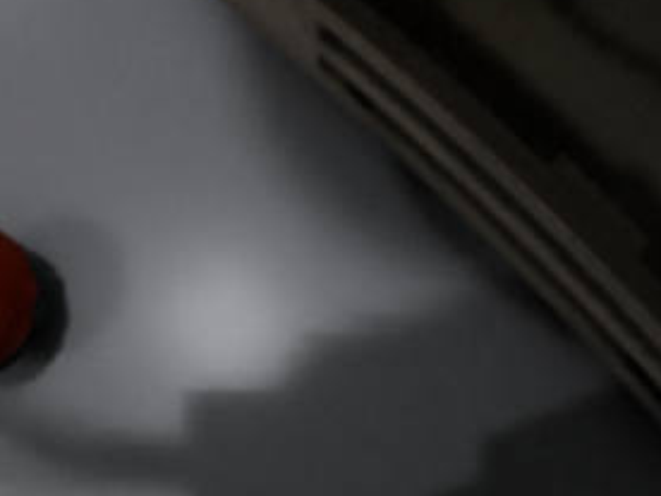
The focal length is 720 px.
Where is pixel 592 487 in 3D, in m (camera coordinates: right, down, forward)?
(0.081, 0.071, 0.202)

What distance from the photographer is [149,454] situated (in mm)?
204

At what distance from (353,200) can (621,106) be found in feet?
0.31

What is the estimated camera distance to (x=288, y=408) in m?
0.21

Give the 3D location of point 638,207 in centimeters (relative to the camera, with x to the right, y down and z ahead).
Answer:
(9.7, -1.5, 21.5)

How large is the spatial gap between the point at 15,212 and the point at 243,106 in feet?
0.27

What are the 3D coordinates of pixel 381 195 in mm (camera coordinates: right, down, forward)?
(16, -16, 221)

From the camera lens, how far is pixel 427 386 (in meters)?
0.21

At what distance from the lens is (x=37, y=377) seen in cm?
20.9

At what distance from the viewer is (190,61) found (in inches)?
9.09

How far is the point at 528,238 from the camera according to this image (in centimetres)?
18.7

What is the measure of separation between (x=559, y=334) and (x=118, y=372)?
0.441ft

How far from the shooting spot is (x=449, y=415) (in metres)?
0.21

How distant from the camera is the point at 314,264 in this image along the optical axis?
216 mm

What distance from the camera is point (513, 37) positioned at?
0.23 m
